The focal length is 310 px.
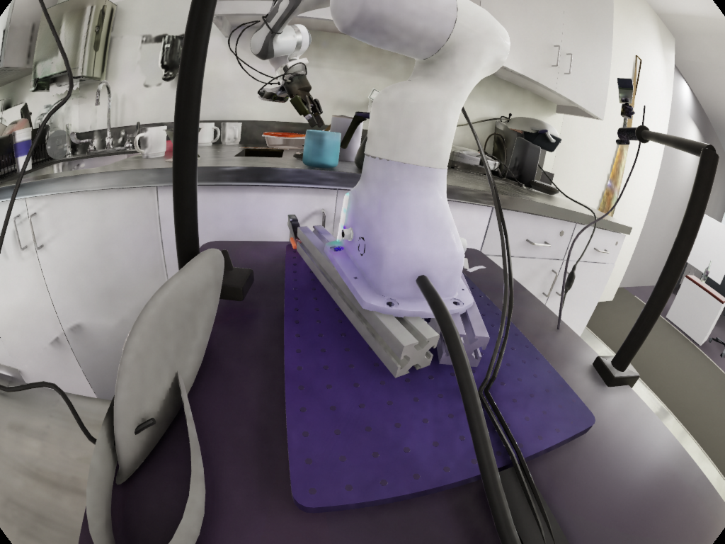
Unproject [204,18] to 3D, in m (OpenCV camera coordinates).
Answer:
(-0.150, -0.241, 0.192)

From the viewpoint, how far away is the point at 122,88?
33.02 inches

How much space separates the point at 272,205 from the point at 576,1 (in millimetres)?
1565

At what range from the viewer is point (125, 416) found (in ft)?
0.508

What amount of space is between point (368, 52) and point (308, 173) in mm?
805

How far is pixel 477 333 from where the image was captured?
0.291 meters

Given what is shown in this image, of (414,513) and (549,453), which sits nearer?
(414,513)

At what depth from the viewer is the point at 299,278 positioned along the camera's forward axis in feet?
1.437

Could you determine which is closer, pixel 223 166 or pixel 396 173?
pixel 396 173

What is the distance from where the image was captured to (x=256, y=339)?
32.5cm

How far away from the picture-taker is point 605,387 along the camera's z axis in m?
0.292

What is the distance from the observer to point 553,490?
17.9 cm

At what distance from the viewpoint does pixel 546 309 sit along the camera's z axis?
0.465 metres

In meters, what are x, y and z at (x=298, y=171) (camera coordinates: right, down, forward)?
(-0.141, -0.222, 0.637)

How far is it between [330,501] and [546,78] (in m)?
1.416

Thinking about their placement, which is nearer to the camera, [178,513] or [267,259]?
[178,513]

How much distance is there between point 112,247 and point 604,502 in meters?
1.014

